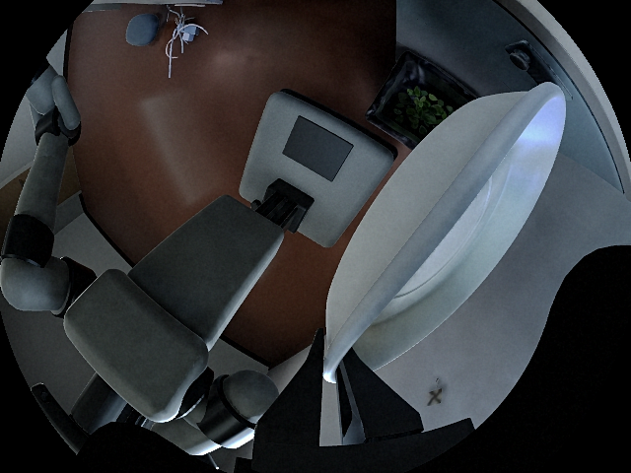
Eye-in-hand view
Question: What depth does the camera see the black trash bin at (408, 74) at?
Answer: 460 millimetres.

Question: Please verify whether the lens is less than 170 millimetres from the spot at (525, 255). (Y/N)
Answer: N.

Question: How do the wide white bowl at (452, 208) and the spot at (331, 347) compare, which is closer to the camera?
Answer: The wide white bowl at (452, 208).

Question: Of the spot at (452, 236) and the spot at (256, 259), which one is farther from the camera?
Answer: The spot at (256, 259).

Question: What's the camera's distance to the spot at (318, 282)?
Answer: 1335 millimetres.

